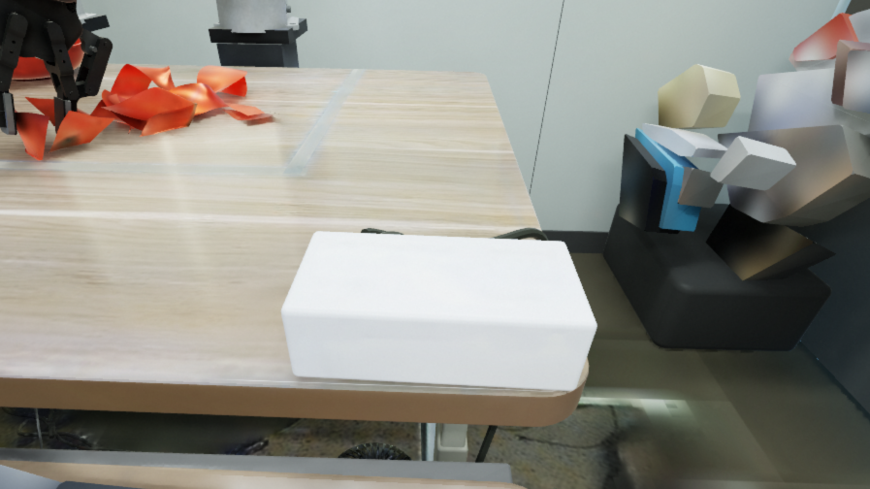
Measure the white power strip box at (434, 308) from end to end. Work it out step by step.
Actual size ≈ 13.6 cm
Endpoints: (285, 301), (594, 317)
Size in pixels = √((594 − 285)² + (317 − 301)²) = 309 px
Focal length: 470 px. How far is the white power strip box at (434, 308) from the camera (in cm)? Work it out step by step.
Depth = focal length × actual size ÷ size in pixels = 470 × 13.6 ÷ 309 = 20.7 cm
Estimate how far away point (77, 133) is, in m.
0.48
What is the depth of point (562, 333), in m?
0.21
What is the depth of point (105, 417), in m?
1.29
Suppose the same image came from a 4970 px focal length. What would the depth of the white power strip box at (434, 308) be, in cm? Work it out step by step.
Depth = focal length × actual size ÷ size in pixels = 4970 × 13.6 ÷ 309 = 218.7 cm
